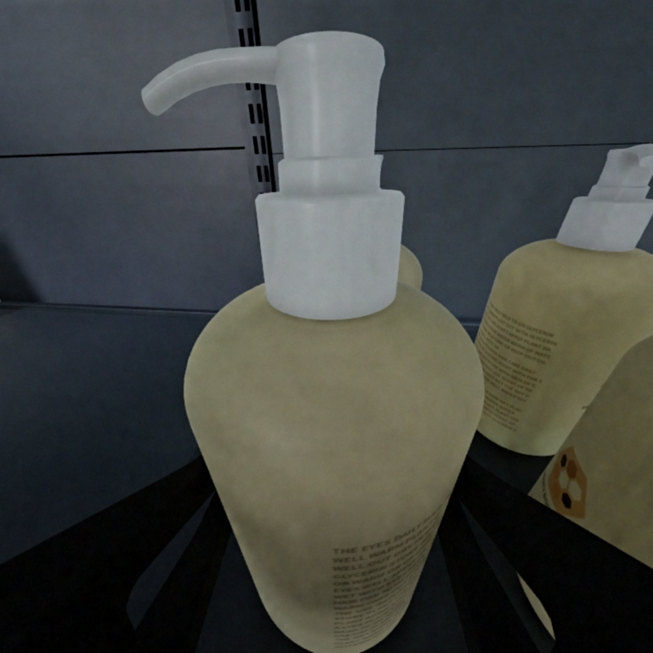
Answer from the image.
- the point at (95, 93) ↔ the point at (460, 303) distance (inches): 17.3
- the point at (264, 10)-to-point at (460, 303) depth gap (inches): 4.0
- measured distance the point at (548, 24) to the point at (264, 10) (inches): 8.8
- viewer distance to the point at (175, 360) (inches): 10.5
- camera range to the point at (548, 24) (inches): 8.0
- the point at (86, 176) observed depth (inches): 11.7
